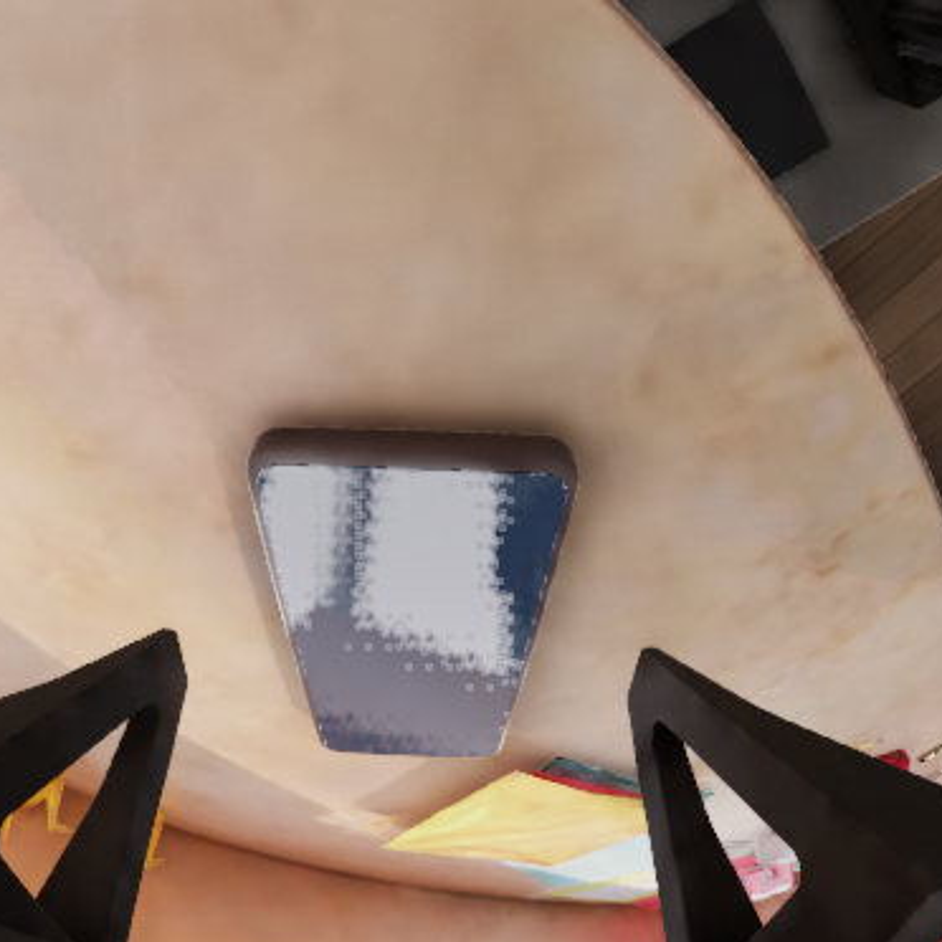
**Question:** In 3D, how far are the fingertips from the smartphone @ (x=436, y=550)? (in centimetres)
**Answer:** The gap from the gripper tips to the smartphone @ (x=436, y=550) is around 4.5 centimetres.

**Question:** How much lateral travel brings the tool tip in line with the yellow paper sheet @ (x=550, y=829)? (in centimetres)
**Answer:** The lateral offset of the yellow paper sheet @ (x=550, y=829) from the gripper fingertips is 7.5 centimetres right.

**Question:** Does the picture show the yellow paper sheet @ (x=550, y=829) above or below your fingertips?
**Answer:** The yellow paper sheet @ (x=550, y=829) appears below the fingertips in the picture.

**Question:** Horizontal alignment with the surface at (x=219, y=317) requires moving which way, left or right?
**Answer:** Compared with the jaws, the surface at (x=219, y=317) is off to the left.

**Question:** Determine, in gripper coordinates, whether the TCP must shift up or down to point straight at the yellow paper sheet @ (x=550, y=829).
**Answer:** In the gripper's own frame, the vertical direction toward the yellow paper sheet @ (x=550, y=829) is down.

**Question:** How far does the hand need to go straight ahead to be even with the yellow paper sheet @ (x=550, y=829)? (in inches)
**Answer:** In the gripper's forward direction, the gap from the tips to the yellow paper sheet @ (x=550, y=829) measures 4.8 inches.

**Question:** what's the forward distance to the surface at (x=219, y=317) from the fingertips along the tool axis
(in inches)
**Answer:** The approach-axis offset between the TCP and the surface at (x=219, y=317) is 1.5 inches.

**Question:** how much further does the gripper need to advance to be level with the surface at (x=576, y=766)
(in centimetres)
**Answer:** For the fingertips to be even with the surface at (x=576, y=766), the arm must advance 10.5 centimetres.

